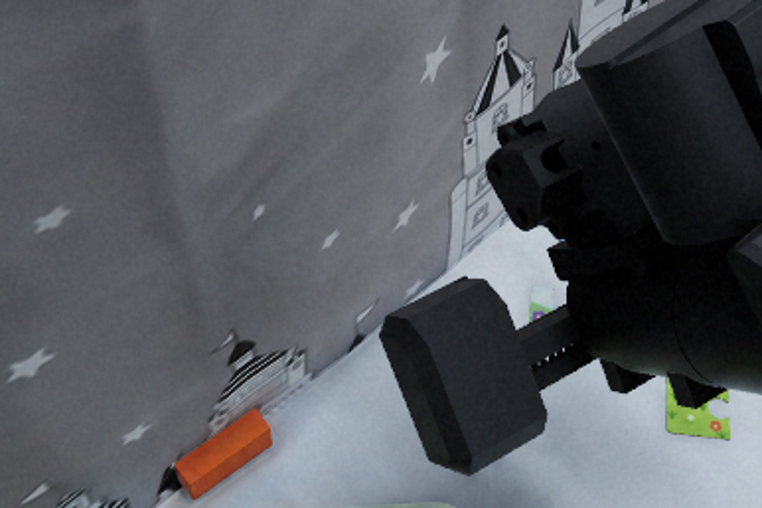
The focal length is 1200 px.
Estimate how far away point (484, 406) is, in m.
0.42
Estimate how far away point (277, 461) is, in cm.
72.4
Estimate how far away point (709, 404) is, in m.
0.77
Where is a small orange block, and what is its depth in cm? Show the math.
Location: (239, 451)
Edge pixels: (181, 484), (268, 423)
Size in pixels = √((268 - 181)² + (484 - 423)²) = 106 px
Physical size ≈ 5.9 cm
Depth = focal length · physical size / size in pixels = 1200 · 5.9 / 106 = 66.8 cm
